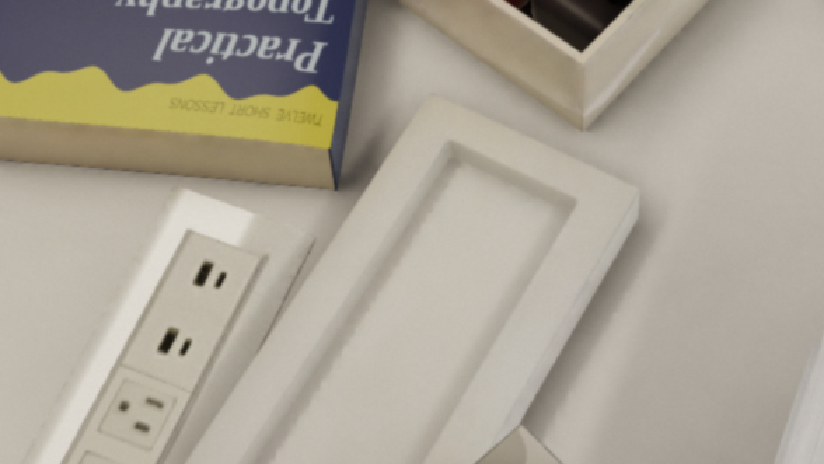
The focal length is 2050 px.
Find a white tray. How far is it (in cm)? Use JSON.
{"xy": [478, 313], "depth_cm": 94.7}
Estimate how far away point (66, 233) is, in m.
1.00
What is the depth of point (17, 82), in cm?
99.8
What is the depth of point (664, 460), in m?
0.91
